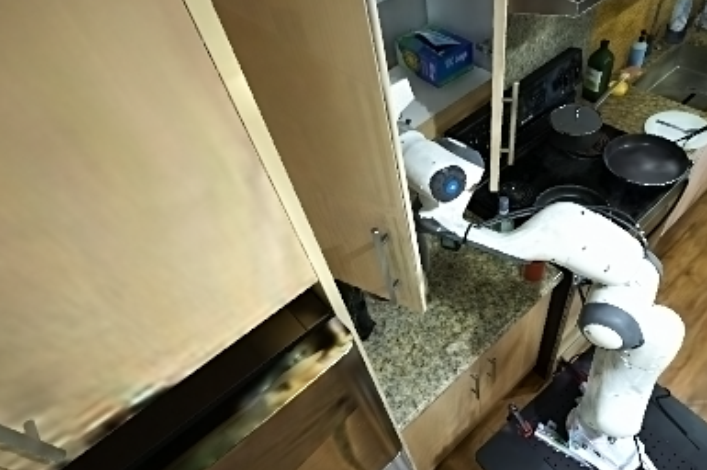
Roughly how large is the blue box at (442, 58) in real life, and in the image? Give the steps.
Actual span: about 20.6 cm
Endpoints: (404, 36), (468, 73)
Apparent span = sqrt((468 - 404)^2 + (73 - 36)^2) = 74 px
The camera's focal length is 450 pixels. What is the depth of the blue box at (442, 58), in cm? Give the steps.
Depth = focal length * actual span / apparent span = 450 * 20.6 / 74 = 125.3 cm
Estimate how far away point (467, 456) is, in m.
2.15
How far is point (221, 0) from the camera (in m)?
0.53
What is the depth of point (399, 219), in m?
0.69
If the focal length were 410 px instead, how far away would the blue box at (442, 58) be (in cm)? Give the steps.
Depth = focal length * actual span / apparent span = 410 * 20.6 / 74 = 114.1 cm
